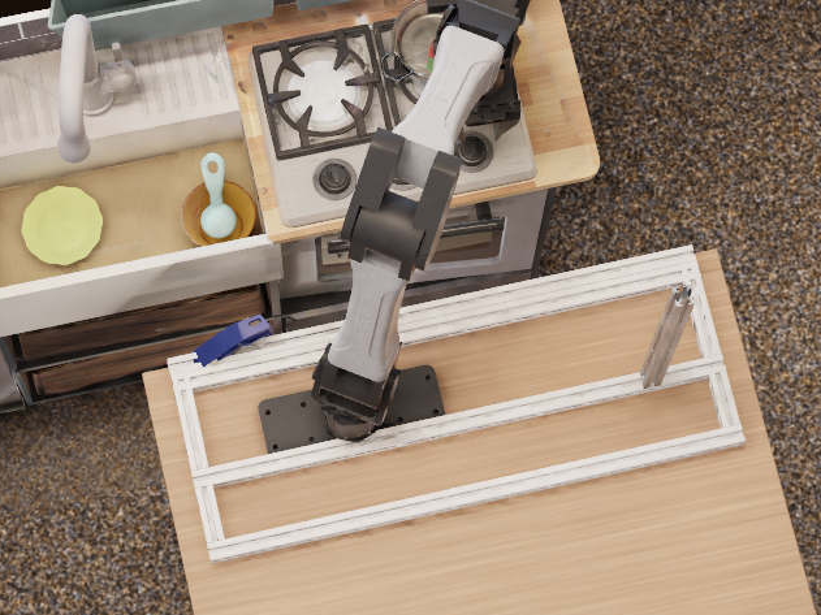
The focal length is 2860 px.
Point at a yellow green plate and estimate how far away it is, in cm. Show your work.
Location: (55, 234)
Edge pixels: (37, 257), (86, 193)
Apparent size = √((86 - 37)² + (257 - 193)²) = 81 px
Physical size ≈ 9.5 cm
Depth = focal length × physical size / apparent size = 2860 × 9.5 / 81 = 335.4 cm
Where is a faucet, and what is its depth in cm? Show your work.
Location: (72, 99)
Edge pixels: (72, 163), (82, 15)
Apparent size = √((82 - 72)² + (163 - 15)²) = 148 px
Physical size ≈ 16.0 cm
Depth = focal length × physical size / apparent size = 2860 × 16.0 / 148 = 309.2 cm
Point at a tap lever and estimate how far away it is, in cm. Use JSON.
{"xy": [121, 79], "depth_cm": 318.9}
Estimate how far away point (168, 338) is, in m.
3.529
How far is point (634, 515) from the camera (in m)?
3.139
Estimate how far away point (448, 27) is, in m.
2.905
